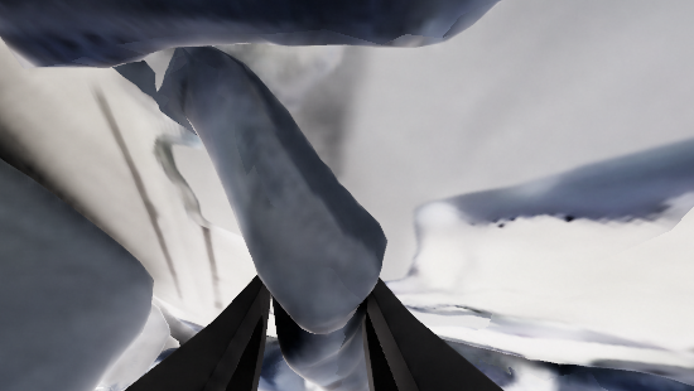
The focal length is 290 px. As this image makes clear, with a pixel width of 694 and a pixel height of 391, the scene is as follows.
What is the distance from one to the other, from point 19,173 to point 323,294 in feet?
0.982

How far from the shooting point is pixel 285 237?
63 millimetres

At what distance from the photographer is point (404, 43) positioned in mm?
55

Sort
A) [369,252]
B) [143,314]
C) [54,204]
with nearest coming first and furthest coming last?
[369,252] < [54,204] < [143,314]

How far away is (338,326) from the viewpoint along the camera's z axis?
7.8cm

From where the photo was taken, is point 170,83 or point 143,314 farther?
point 143,314

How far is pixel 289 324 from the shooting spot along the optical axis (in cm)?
9.1

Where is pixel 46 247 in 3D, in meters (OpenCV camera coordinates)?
(-0.206, 0.035, 0.186)

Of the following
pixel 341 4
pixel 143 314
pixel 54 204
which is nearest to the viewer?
pixel 341 4

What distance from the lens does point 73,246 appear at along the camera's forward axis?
0.210 meters

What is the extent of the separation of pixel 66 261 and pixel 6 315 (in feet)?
0.192

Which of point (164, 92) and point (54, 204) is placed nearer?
point (164, 92)

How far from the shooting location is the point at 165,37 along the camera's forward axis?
0.182ft

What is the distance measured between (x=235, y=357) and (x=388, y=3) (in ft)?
0.268

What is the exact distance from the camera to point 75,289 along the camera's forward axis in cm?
19.3

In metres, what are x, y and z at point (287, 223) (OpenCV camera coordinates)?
(-0.014, 0.006, 0.063)

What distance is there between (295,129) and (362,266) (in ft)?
0.119

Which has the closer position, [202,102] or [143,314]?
[202,102]

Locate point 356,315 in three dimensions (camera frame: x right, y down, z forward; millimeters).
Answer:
(2, 34, 89)

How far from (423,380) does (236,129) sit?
6.2 cm

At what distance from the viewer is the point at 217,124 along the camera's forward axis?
0.069m

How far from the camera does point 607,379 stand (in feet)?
0.564

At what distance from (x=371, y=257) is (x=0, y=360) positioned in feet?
0.643
